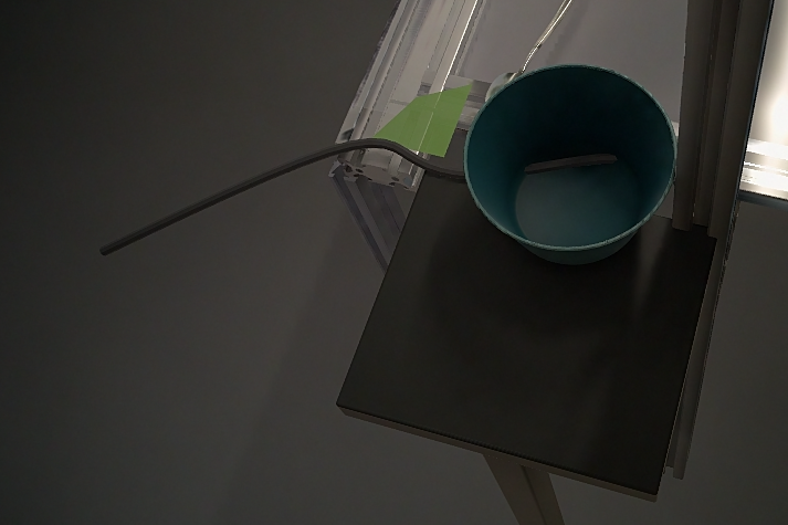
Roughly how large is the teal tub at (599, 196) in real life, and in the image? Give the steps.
True size ≈ 13.6 cm
Edges: (502, 230), (638, 83)
Size in pixels = √((638 − 502)² + (230 − 83)²) = 200 px
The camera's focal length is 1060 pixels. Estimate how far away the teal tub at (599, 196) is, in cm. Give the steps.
Depth = focal length × true size ÷ size in pixels = 1060 × 13.6 ÷ 200 = 72.1 cm
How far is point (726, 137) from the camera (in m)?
0.622
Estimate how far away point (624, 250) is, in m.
0.745
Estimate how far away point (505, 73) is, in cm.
80.9
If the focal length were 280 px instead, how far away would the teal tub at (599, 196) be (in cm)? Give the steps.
Depth = focal length × true size ÷ size in pixels = 280 × 13.6 ÷ 200 = 19.0 cm
